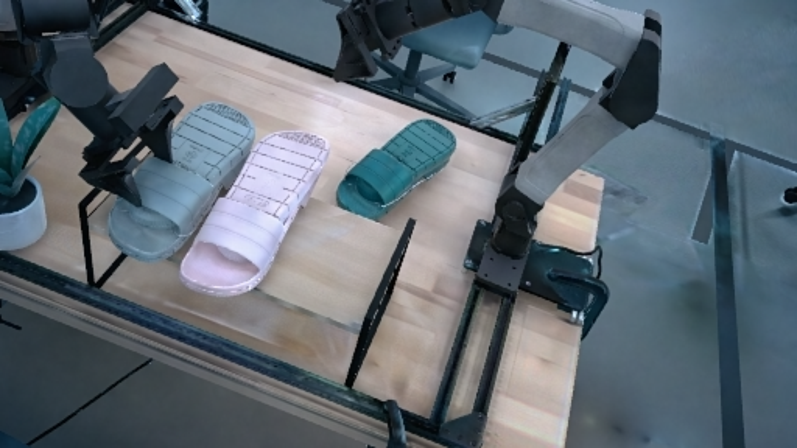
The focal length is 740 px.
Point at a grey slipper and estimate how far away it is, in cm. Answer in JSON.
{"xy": [164, 192], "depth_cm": 95.8}
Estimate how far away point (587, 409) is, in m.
2.151
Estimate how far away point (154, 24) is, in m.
1.575
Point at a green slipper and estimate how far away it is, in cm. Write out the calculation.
Pixel: (382, 171)
Edge pixels: (356, 161), (395, 206)
Span in the image = √((395 − 356)² + (206 − 161)²) = 60 px
Physical span ≈ 10.6 cm
Depth = focal length × physical span ÷ span in the image = 740 × 10.6 ÷ 60 = 130.7 cm
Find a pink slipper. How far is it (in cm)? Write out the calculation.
Pixel: (223, 224)
Edge pixels: (202, 225), (273, 261)
Span in the image = √((273 − 202)² + (261 − 225)²) = 80 px
Physical span ≈ 10.1 cm
Depth = focal length × physical span ÷ span in the image = 740 × 10.1 ÷ 80 = 93.4 cm
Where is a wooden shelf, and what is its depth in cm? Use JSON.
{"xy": [344, 255], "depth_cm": 102.9}
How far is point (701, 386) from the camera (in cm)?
230.1
